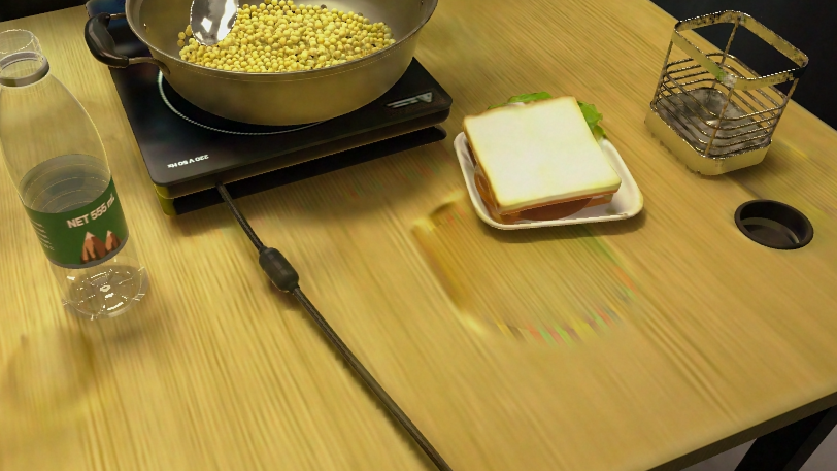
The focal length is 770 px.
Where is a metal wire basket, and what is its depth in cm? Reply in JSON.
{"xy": [709, 118], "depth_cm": 74.6}
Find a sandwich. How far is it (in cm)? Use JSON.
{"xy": [562, 175], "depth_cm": 65.0}
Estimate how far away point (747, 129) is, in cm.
72.5
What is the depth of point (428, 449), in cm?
49.8
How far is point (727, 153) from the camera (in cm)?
68.4
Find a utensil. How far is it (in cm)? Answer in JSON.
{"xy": [211, 30], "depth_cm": 51.9}
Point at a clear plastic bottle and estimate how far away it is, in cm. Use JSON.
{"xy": [75, 195], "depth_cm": 51.5}
